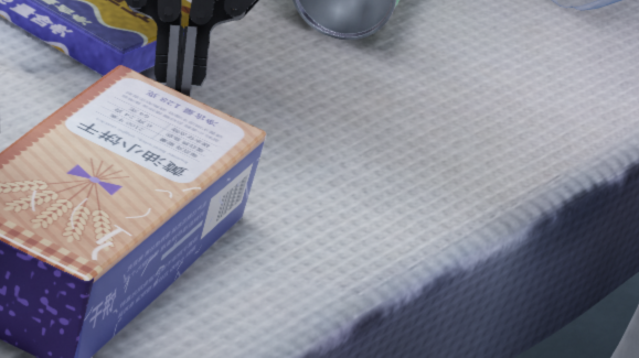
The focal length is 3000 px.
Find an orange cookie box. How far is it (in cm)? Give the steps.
Position in the image: (43, 286)
Opposite edges: (18, 138), (163, 291)
Size in the image = √((163 - 18)² + (291 - 138)²) = 211 px
True size ≈ 10.6 cm
Depth = focal length · true size / size in the image = 3000 · 10.6 / 211 = 150.7 cm
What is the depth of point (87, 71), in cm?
169.4
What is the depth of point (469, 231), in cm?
163.0
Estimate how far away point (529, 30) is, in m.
1.873
